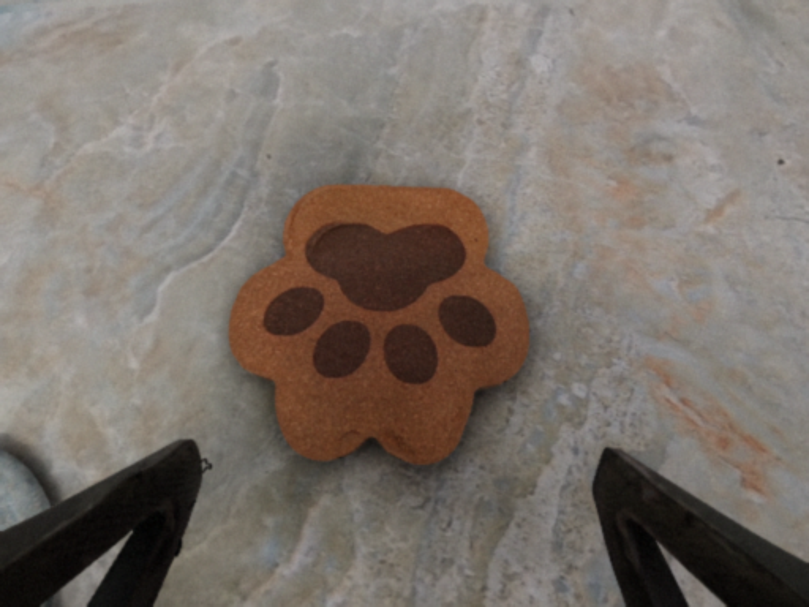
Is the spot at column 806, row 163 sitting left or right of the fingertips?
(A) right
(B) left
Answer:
A
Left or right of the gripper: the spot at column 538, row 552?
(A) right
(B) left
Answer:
A
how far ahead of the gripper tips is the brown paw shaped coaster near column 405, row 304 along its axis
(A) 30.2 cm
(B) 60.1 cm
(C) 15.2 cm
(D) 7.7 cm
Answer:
D
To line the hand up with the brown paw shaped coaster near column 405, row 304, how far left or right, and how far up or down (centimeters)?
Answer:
Right by 0.2 cm, up by 0.7 cm
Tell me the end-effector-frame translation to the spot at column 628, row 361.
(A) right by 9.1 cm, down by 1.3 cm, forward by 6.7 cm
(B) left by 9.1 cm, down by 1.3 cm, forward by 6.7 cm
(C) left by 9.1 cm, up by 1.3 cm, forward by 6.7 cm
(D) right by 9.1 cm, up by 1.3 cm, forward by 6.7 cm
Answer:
A
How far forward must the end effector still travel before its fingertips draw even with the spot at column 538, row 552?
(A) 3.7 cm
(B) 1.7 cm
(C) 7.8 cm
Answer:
B
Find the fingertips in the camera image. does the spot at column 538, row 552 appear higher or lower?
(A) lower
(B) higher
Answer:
A
